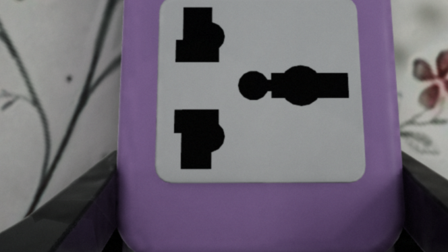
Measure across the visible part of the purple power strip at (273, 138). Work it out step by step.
Actual span ≈ 4.7 cm
Edge pixels: (118, 138), (400, 138)
Span in the image = 400 - 118 = 282 px
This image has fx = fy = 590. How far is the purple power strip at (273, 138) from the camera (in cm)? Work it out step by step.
Depth = focal length * actual span / span in the image = 590 * 4.7 / 282 = 9.8 cm
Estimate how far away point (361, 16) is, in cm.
10.3
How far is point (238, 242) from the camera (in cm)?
9.4
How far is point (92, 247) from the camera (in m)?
0.08
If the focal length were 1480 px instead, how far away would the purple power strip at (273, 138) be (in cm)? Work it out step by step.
Depth = focal length * actual span / span in the image = 1480 * 4.7 / 282 = 24.7 cm
